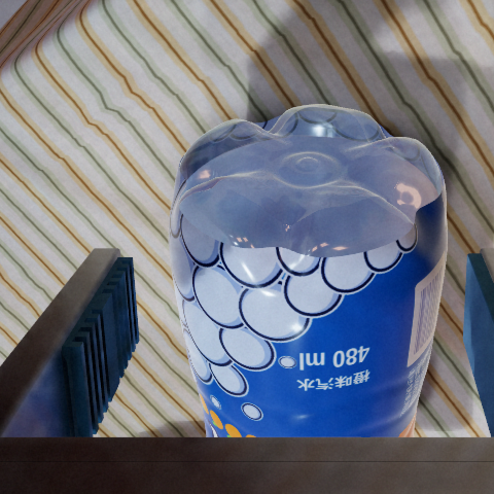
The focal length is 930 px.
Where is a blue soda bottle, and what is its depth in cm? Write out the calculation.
Location: (343, 256)
Opposite edges: (172, 270), (444, 270)
Size in the image = 444 - 172 = 272 px
Physical size: about 6.2 cm
Distance from the camera = focal length * physical size / size in the image = 930 * 6.2 / 272 = 21.2 cm
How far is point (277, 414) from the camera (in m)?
0.220
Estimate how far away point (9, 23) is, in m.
0.303
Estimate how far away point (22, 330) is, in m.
0.323
